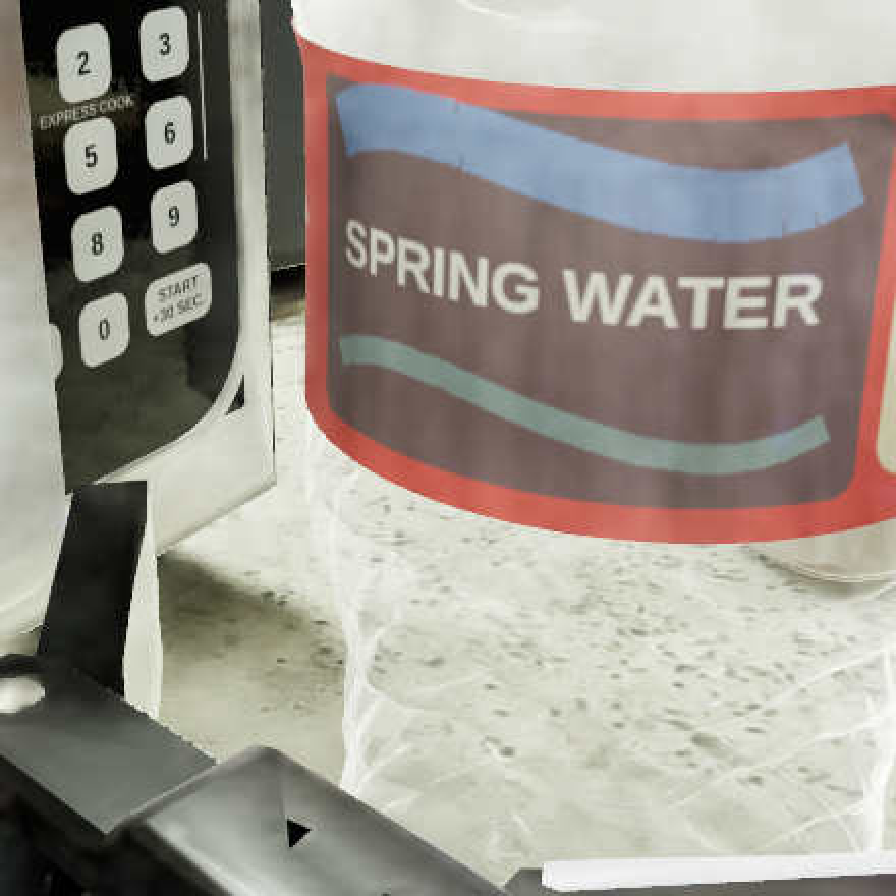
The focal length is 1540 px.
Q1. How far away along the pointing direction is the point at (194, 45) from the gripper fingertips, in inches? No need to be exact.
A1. Approximately 4 inches.

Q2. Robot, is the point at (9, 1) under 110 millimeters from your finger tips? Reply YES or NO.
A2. YES.

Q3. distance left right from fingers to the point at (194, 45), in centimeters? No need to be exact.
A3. Left 4 centimeters.

